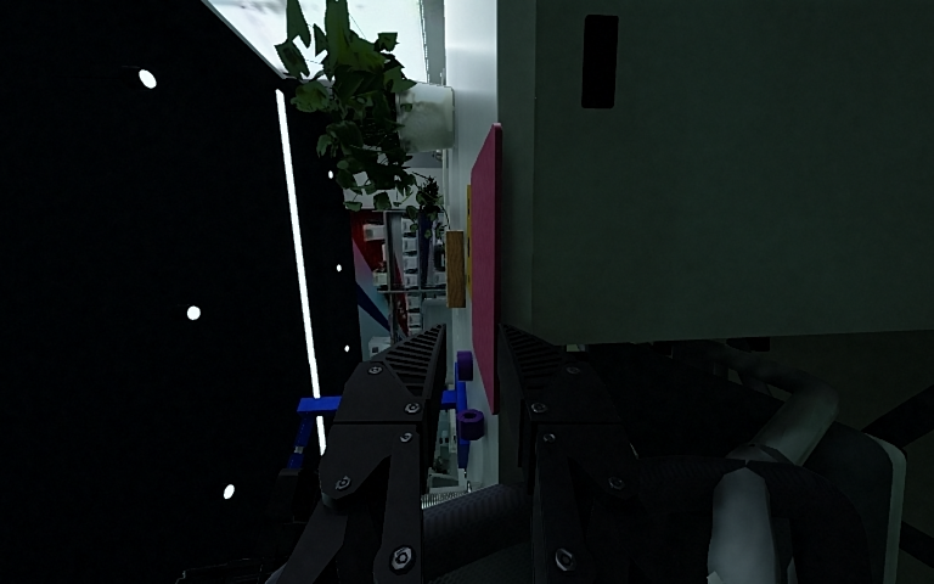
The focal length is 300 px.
Operator: How far away along the pointing direction is the point at 681,4 from the gripper fingertips, in cm?
Robot: 9.1 cm
Operator: How far forward is the pink plate seen at 494,181, measured from the fingertips along where the gripper points, in cm?
Robot: 2.3 cm
Operator: To center the pink plate seen at 494,181 on the gripper's axis, what sideways and vertical motion is required, in cm?
Robot: 1.2 cm right / 8.4 cm up
